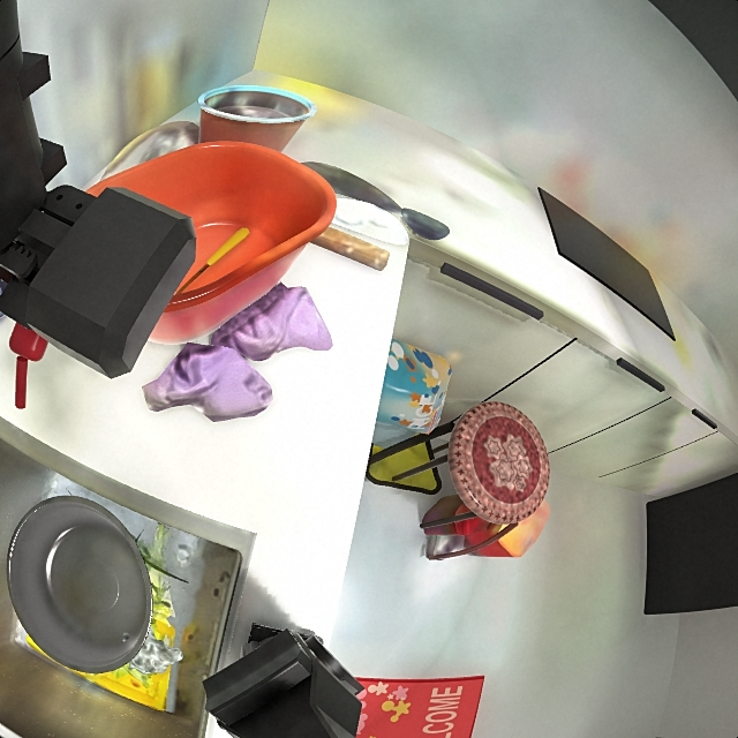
Which sits in front relative to the camera, the grey metal bowl located at (95,580) or the red stool located at (505,476)?
the grey metal bowl

the purple cloth located at (280,314) or the red utensil located at (20,343) nearer to camera
the red utensil

Tell me the distance from the camera to the surface at (275,656).
approximately 145 millimeters

For the surface at (5,260) and the dark grey utensil located at (336,175), whose distance to the camera is larger?
the dark grey utensil located at (336,175)

Need depth of the surface at (110,664) from the camera.
approximately 238 millimeters

How much distance lies between the dark grey utensil located at (336,175) and the surface at (275,656), point to point?
approximately 649 millimeters

Determine whether the surface at (221,706) is positioned at a distance of less than 60 millimeters from the camera. True or false?
false

Depth ordering question: the surface at (305,323) in front of the surface at (263,680) relative to the camera? True or false?
false

